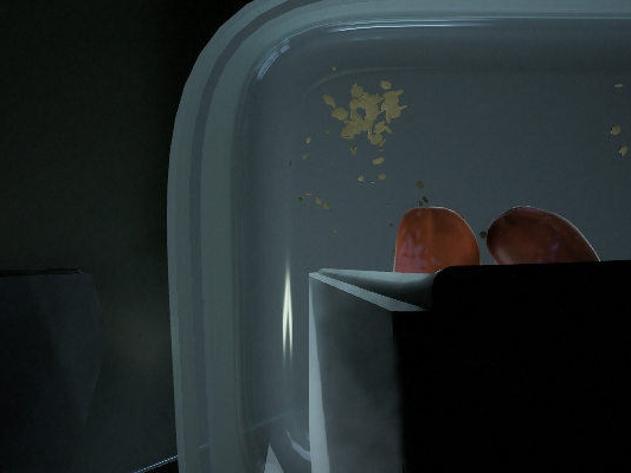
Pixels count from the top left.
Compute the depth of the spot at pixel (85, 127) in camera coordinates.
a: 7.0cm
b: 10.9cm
b
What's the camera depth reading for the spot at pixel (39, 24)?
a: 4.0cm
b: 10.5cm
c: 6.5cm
b
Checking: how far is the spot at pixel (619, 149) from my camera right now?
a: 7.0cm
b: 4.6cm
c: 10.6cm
c
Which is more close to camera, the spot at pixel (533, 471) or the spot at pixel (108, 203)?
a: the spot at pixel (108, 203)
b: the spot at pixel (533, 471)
b
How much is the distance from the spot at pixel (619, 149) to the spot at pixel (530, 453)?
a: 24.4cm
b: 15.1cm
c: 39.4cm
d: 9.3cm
d
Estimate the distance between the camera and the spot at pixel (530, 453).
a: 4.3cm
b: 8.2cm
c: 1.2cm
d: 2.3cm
d
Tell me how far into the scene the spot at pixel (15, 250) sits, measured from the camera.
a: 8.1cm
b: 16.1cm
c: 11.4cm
c
